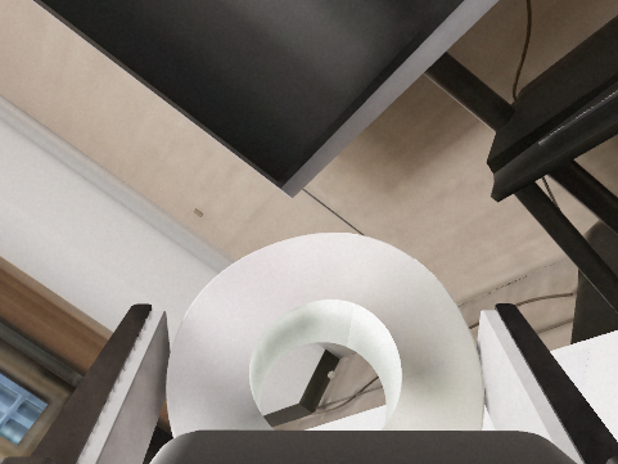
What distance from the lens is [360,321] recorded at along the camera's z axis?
0.442ft

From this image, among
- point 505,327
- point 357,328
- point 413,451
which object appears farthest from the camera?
point 357,328

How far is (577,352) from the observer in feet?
1.655

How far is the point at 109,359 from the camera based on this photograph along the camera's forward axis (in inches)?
4.19

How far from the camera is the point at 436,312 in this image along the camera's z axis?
0.417ft

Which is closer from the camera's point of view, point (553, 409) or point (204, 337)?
point (553, 409)

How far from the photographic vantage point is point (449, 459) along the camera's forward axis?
2.9 centimetres

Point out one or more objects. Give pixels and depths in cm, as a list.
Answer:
- white tape roll (440, 387): 12.0 cm

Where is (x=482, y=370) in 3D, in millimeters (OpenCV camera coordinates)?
(37, 29, 123)

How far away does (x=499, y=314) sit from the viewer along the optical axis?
0.398 feet

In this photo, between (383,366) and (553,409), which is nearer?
(553,409)

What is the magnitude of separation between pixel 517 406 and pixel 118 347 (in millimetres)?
73

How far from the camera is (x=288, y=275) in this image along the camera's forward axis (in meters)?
0.133

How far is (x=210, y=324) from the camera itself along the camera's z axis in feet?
0.413

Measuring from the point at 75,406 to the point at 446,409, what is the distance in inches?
2.76

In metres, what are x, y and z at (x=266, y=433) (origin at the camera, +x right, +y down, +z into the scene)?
(-0.002, 0.011, 0.033)

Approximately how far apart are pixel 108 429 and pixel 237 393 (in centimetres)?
3.3

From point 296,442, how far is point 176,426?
92 millimetres
